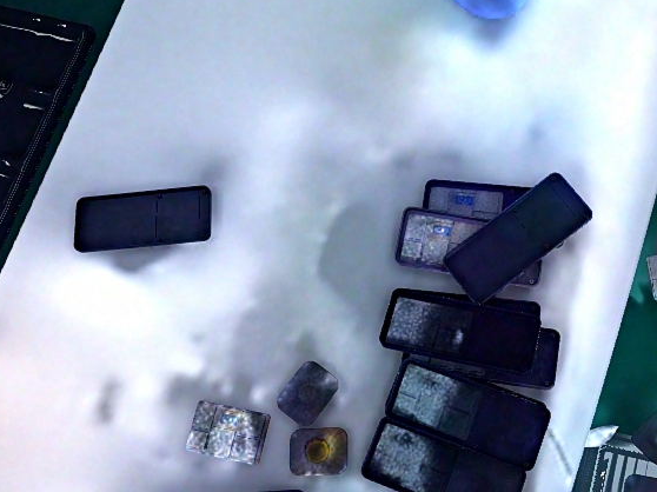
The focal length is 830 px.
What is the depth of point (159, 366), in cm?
72.7
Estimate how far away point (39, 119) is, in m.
0.85
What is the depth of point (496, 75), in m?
0.78
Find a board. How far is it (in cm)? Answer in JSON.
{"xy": [232, 429], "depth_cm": 70.3}
